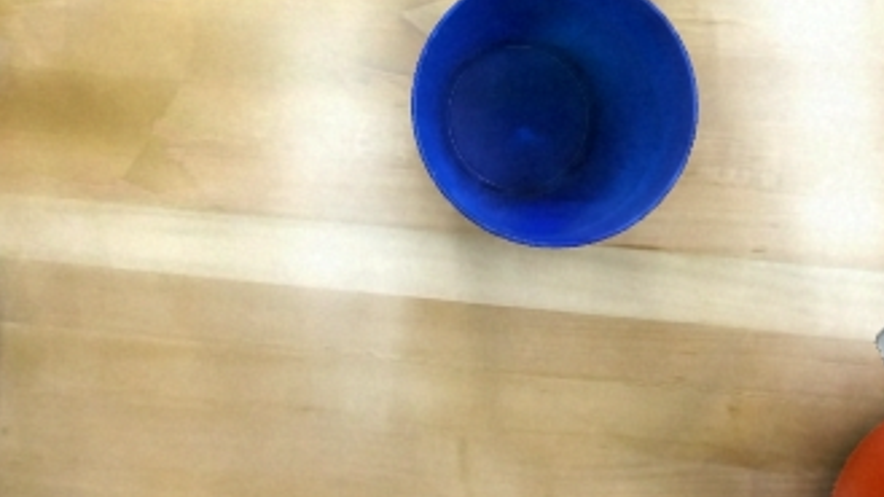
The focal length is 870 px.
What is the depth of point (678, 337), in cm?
33.6
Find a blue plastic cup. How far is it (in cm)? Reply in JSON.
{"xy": [570, 52], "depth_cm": 32.9}
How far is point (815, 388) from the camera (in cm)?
33.2
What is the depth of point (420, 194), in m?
0.345
